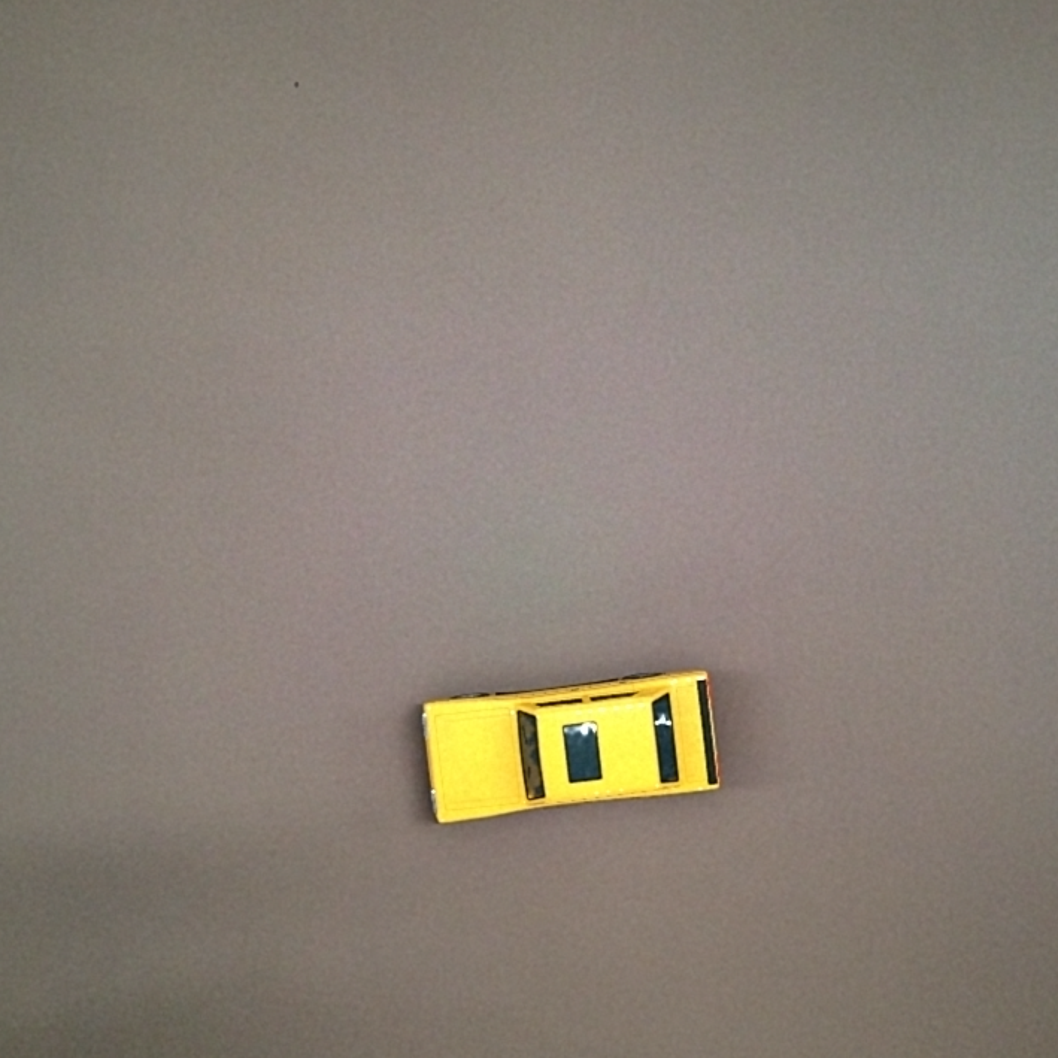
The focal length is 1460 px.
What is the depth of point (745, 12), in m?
0.572
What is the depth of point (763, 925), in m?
0.579
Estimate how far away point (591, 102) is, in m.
0.570
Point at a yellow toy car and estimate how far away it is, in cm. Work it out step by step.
Position in the image: (540, 767)
Edge pixels: (428, 761), (712, 727)
Size in pixels = sqrt((712 - 428)**2 + (761 - 727)**2) = 286 px
Real size ~ 10.7 cm
Distance = focal length * real size / size in pixels = 1460 * 10.7 / 286 = 54.6 cm
